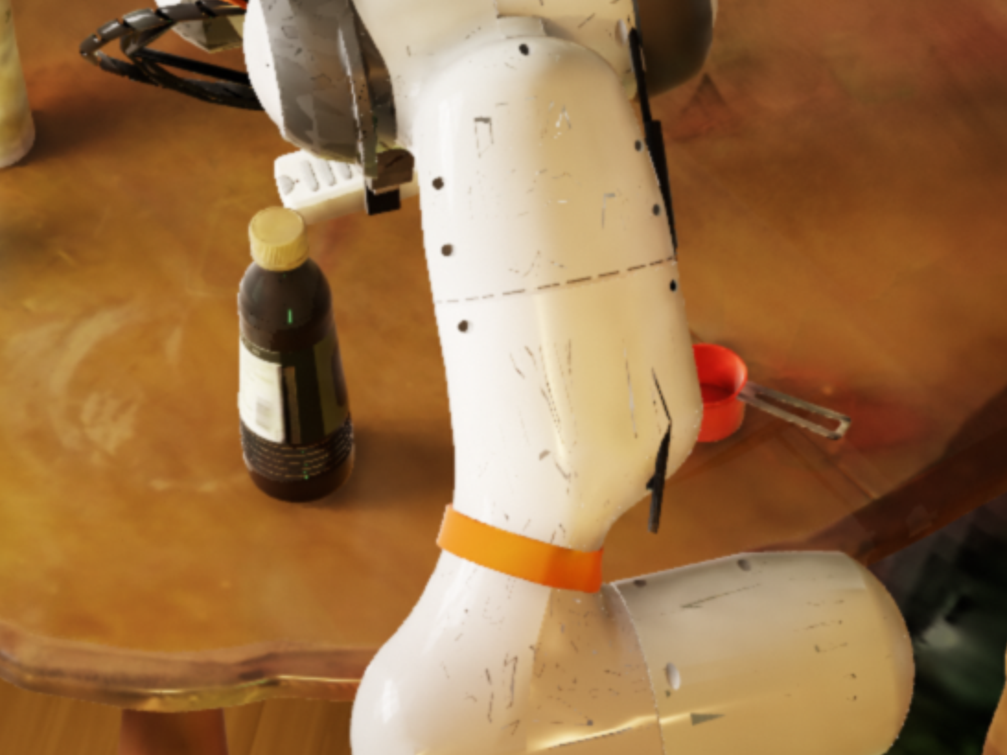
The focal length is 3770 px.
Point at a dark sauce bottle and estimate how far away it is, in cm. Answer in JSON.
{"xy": [286, 394], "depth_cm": 221.5}
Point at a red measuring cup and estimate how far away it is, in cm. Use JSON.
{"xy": [726, 407], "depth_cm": 228.9}
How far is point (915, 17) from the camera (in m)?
2.555
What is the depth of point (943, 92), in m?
2.506
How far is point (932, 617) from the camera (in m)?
2.550
